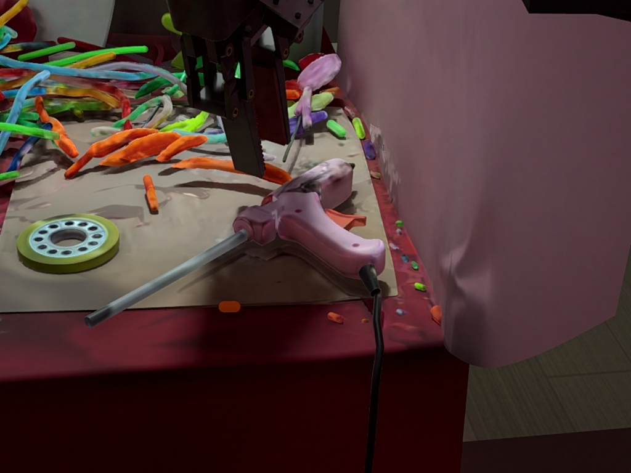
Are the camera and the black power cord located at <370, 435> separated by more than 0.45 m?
yes
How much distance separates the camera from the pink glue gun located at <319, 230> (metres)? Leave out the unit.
0.802
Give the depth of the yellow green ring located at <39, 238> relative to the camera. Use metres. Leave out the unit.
0.826
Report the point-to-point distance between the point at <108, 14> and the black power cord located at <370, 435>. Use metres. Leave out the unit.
0.577
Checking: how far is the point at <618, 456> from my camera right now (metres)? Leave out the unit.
1.800
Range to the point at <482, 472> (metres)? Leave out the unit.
1.766
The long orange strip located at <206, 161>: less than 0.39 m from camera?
no
